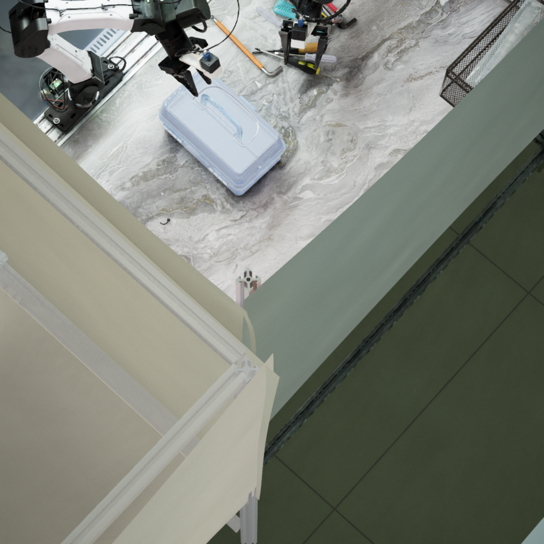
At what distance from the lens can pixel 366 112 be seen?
11.947 ft

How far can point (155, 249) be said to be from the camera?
8.750 ft

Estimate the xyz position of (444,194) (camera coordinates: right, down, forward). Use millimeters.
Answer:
(353, -158, 3255)

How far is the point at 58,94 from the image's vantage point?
11.956 feet

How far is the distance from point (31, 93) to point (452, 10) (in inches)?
39.34

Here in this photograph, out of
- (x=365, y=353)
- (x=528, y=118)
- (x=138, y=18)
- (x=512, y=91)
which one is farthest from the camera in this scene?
(x=365, y=353)

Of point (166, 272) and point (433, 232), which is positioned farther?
point (433, 232)

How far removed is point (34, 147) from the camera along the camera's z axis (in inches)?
108.81

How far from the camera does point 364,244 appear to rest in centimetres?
292.0

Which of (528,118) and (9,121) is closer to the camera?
(9,121)

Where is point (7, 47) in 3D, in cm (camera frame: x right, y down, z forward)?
(-61.1, -52.0, 367.8)

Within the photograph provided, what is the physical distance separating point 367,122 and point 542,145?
82.5cm

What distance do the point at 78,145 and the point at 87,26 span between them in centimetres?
40.3

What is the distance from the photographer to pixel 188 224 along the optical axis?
3.55 metres

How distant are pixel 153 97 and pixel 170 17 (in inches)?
14.16

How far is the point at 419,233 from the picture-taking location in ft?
11.06

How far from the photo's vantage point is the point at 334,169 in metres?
3.60

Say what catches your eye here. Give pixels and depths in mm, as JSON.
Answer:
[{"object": "light blue tool box", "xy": [240, 162], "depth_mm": 3458}]
